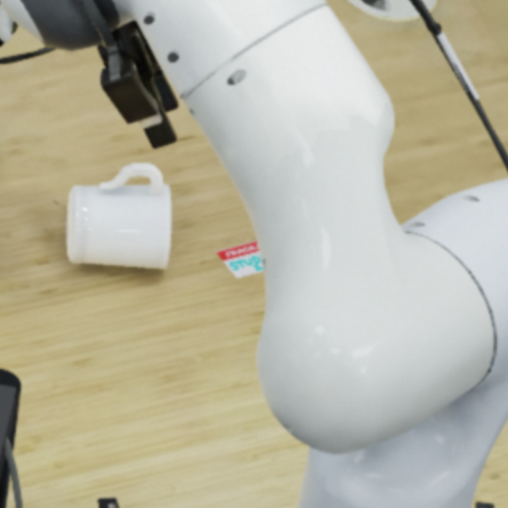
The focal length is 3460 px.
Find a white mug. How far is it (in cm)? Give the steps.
Pixel: (141, 229)
Edges: (67, 215), (170, 215)
Apparent span = 170 - 67 = 103 px
Actual span ≈ 9.2 cm
Distance = focal length × actual span / apparent span = 3460 × 9.2 / 103 = 309.0 cm
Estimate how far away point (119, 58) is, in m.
2.771
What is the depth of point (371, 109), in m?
2.126
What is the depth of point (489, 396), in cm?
217.6
